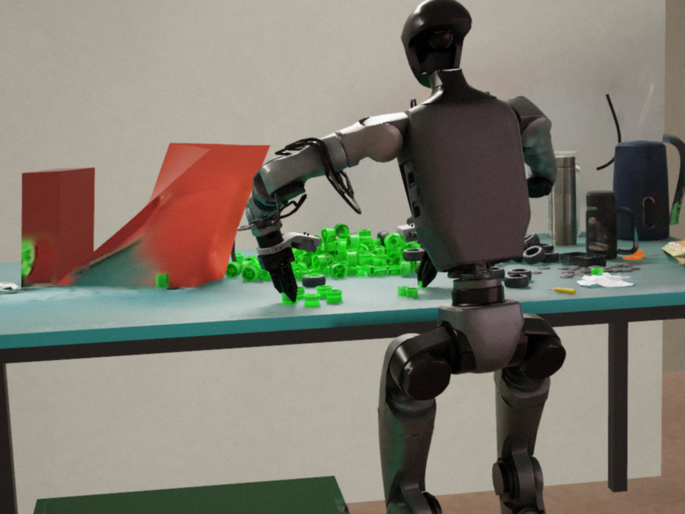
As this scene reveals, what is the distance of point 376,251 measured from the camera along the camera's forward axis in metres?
2.543

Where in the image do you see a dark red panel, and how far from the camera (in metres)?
[45,225], 2.451 metres

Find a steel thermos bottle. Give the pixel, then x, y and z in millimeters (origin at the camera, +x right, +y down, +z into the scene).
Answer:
[566,218], at (557, -96, 2785)

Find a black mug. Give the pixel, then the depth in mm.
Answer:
(605,230), 2547 mm

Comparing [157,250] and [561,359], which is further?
[157,250]

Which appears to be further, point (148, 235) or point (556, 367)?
point (148, 235)

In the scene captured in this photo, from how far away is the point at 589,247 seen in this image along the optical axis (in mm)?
2572

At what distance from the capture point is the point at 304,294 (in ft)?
7.045

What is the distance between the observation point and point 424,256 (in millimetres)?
2299

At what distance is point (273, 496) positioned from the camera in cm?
207.1

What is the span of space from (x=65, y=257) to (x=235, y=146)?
45.2 centimetres

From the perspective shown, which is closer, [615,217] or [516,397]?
[516,397]

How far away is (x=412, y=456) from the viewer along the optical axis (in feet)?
6.593

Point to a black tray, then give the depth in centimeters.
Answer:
[566,258], 250.0 centimeters

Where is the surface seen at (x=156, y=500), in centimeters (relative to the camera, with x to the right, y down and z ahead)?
(-34.0, 44.4, 204.0)

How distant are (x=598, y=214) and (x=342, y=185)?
34.68 inches

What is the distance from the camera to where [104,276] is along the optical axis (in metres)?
2.434

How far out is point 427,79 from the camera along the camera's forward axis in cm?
201.4

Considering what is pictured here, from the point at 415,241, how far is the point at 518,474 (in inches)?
25.41

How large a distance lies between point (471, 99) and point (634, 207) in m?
1.032

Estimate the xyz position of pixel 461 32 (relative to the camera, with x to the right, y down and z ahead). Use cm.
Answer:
(21.3, -40.3, 200.9)

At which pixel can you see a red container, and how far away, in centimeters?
(202,229), 238.8 centimeters
